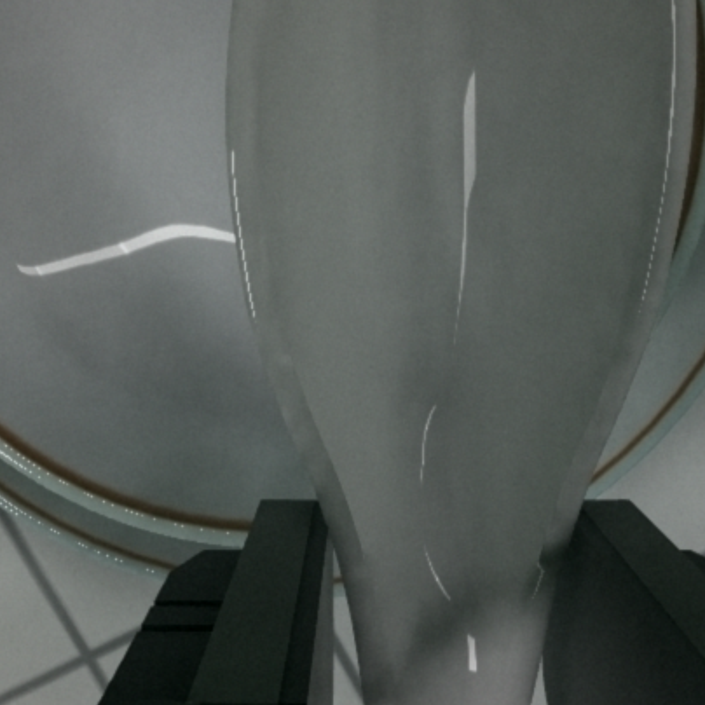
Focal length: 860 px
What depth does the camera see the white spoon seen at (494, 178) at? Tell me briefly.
The camera is 80 mm from the white spoon seen at (494, 178).
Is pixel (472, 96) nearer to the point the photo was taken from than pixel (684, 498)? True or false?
True
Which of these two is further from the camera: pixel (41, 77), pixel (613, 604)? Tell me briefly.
Pixel (41, 77) is farther.
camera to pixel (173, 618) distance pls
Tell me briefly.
Close to 65 mm.
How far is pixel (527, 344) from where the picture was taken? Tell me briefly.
The depth is 80 mm.
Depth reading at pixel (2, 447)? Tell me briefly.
Depth: 123 mm.
